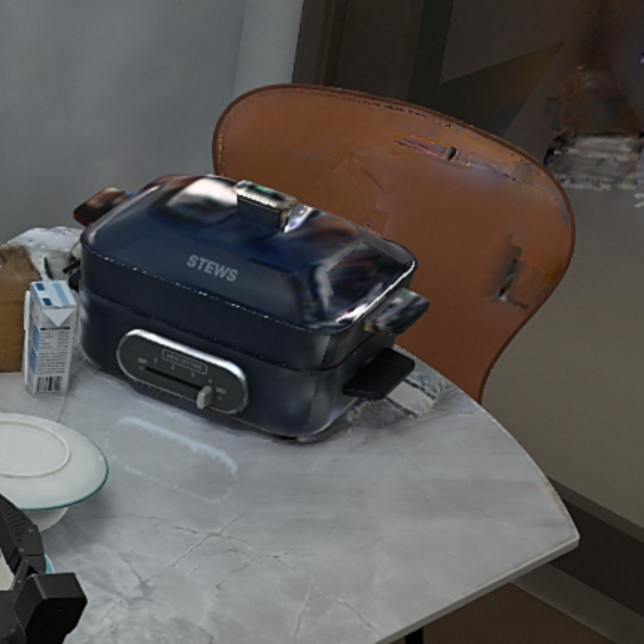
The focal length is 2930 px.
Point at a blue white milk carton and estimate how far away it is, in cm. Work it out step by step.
Location: (46, 361)
Opposite edges: (46, 396), (51, 281)
Apparent size = √((51 - 46)² + (396 - 281)²) = 115 px
Real size ≈ 12.3 cm
Distance = focal length · real size / apparent size = 2930 · 12.3 / 115 = 313.4 cm
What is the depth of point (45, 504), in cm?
283.3
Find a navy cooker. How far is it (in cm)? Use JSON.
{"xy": [121, 278], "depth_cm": 309.5}
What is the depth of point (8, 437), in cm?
292.1
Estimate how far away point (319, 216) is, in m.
3.156
